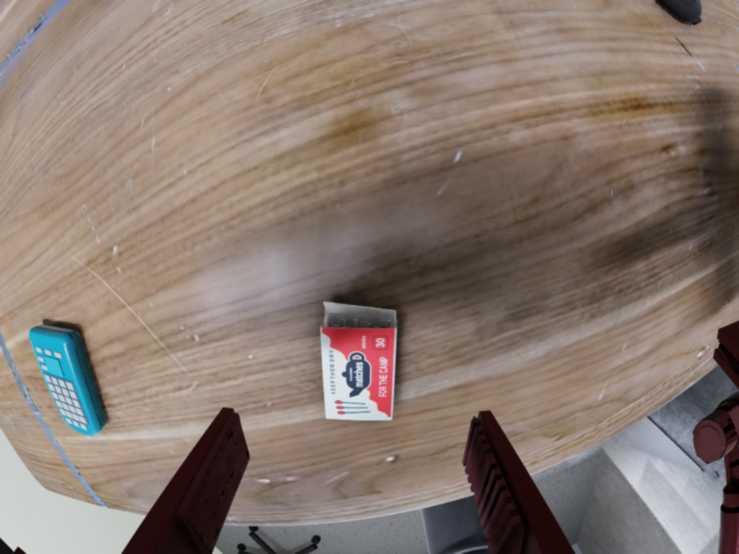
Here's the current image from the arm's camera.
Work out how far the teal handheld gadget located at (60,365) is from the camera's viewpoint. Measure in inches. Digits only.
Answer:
6.0
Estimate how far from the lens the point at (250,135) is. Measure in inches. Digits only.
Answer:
5.4
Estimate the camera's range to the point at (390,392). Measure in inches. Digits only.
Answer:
6.1
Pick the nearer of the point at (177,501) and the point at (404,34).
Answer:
point at (177,501)
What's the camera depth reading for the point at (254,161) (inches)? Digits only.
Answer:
5.5
